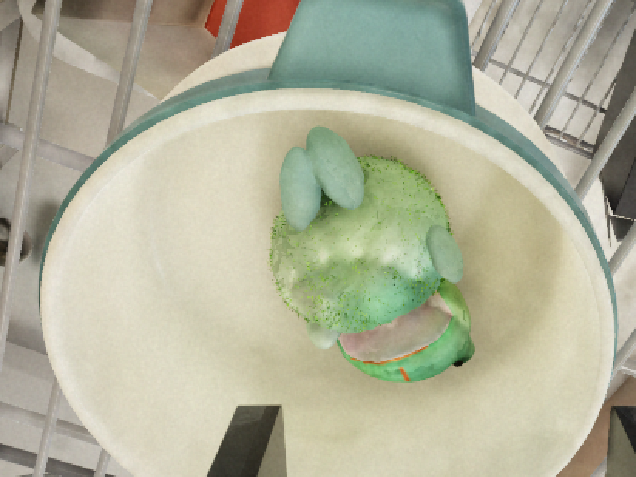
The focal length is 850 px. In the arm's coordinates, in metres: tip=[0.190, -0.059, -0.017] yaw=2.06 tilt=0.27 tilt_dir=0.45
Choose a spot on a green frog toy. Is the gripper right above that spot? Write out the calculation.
Green frog toy: pixel (351, 229)
Where the gripper would land: (442, 217)
Offset right in the image ≈ -0.022 m
Offset up in the image ≈ 0.004 m
Image right, in the arm's axes = (cos(yaw), sin(yaw)) = (cos(2.06), sin(2.06)) = (-0.470, 0.883)
Image up, in the arm's axes = (-sin(yaw), cos(yaw)) = (-0.883, -0.470)
Move = offset right · image right + offset up · image up = -0.022 · (-0.470, 0.883) + 0.004 · (-0.883, -0.470) = (0.007, -0.021) m
Goal = tip + move = (0.190, -0.059) + (0.007, -0.021) = (0.197, -0.080) m
Distance to move = √(0.007² + (-0.021)²) = 0.022 m
Lined up (within 0.02 m)? 0.022 ≥ 0.02, so no
